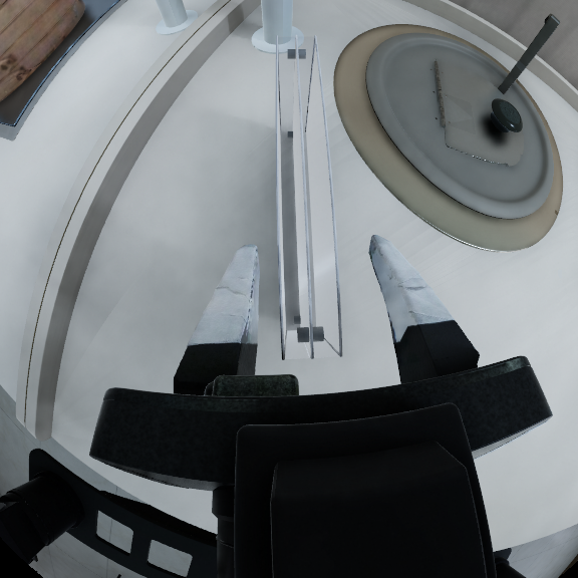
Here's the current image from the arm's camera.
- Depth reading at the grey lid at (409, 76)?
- 8.2 inches
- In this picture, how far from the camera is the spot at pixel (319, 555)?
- 0.8 inches
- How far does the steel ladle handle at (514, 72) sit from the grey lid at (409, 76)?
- 5.8 inches
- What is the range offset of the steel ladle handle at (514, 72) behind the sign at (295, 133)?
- 2.9 inches
